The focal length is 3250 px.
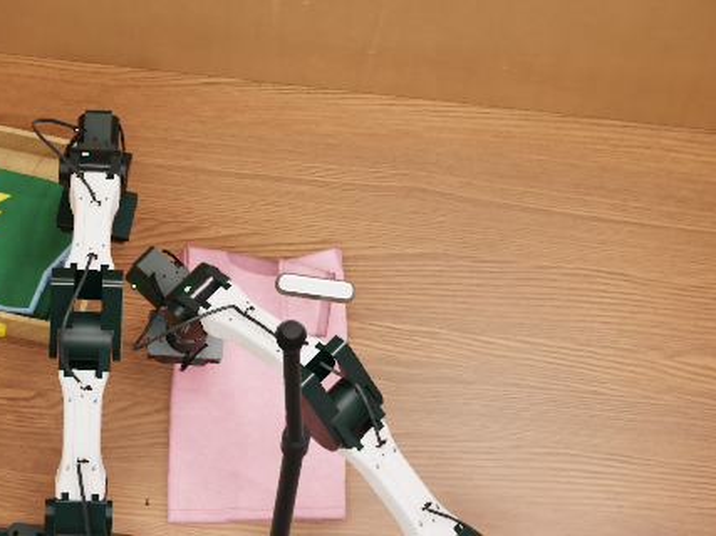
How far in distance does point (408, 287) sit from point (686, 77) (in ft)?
1.617

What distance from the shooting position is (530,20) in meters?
4.483

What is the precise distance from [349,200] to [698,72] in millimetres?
526

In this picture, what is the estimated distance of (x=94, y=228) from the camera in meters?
4.151

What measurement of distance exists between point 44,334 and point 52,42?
17.74 inches

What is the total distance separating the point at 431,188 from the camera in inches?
182.90

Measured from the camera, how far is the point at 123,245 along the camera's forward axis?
4.571 metres

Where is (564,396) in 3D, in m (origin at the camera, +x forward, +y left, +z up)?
(4.521, -0.287, -0.179)

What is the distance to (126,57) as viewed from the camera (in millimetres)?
4671

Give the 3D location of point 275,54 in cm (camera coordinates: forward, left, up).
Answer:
(462.6, 11.7, 30.4)

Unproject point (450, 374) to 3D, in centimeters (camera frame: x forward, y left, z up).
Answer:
(452.2, -12.8, -14.8)

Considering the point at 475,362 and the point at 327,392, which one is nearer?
the point at 327,392

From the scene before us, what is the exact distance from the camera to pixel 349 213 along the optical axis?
181.84 inches

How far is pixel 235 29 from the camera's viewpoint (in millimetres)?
4571

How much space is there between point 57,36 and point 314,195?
0.430 m

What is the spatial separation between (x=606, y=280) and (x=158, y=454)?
68.8 centimetres

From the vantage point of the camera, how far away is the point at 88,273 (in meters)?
4.104

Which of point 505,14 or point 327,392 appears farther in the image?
point 505,14

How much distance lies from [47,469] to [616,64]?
977 mm

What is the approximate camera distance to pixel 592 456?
4.485 meters
